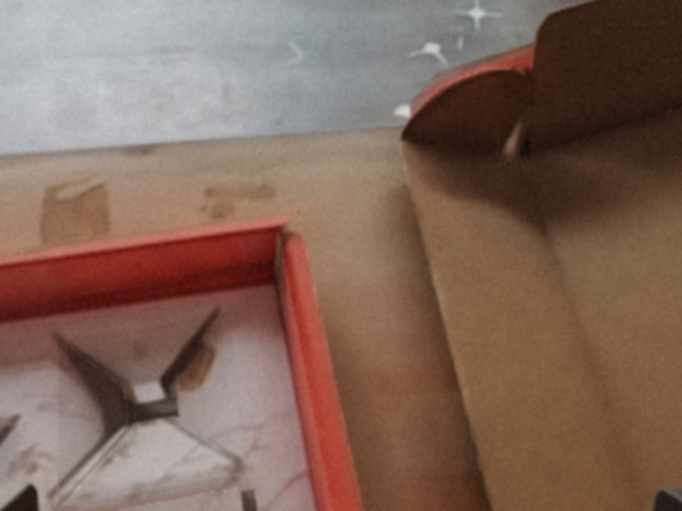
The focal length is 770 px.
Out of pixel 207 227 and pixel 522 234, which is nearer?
pixel 207 227

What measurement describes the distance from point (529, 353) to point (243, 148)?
0.763ft

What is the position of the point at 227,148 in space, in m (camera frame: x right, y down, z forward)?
(-0.077, -0.072, 0.517)

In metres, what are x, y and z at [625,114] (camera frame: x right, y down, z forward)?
(0.183, -0.090, 0.506)

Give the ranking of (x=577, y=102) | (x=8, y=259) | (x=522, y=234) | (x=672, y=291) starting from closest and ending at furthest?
(x=8, y=259) < (x=672, y=291) < (x=522, y=234) < (x=577, y=102)

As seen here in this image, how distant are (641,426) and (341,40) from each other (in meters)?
1.467

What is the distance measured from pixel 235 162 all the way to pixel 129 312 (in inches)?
6.07

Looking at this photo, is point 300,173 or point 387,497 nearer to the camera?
point 387,497

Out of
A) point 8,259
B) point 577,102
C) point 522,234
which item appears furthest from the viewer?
point 577,102

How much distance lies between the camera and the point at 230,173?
1.654ft

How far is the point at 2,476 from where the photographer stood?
340 mm

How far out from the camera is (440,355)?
42.7cm

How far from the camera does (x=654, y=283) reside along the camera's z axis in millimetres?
439

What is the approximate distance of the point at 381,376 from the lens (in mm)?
419

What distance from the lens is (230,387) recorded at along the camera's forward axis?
0.368m

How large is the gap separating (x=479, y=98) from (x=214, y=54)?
1307 millimetres

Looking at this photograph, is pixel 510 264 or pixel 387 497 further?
pixel 510 264

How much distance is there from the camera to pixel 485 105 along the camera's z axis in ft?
1.615

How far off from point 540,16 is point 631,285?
1.516 meters

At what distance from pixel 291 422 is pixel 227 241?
0.325ft

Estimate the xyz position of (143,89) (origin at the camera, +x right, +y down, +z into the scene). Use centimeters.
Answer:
(-41.8, -34.9, 161.8)

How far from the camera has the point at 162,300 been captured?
39.7 cm

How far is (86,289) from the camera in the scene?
0.395 metres
